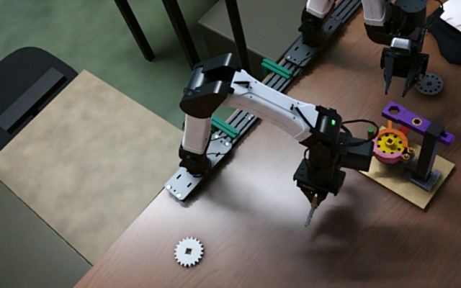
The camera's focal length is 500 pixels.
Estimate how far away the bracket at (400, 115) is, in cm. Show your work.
Real span ≈ 9.5 cm
Edges: (385, 108), (427, 128)
Span in the image = √((427 − 385)² + (128 − 108)²) = 47 px
Depth = focal length × real span / span in the image = 500 × 9.5 / 47 = 101.1 cm
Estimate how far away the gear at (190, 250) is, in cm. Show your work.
Real span ≈ 6.5 cm
Edges: (176, 256), (202, 247)
Span in the image = √((202 − 176)² + (256 − 247)²) = 28 px
Depth = focal length × real span / span in the image = 500 × 6.5 / 28 = 116.1 cm
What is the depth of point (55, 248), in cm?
130.0
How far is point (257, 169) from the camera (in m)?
1.286
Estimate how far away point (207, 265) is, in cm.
118.3
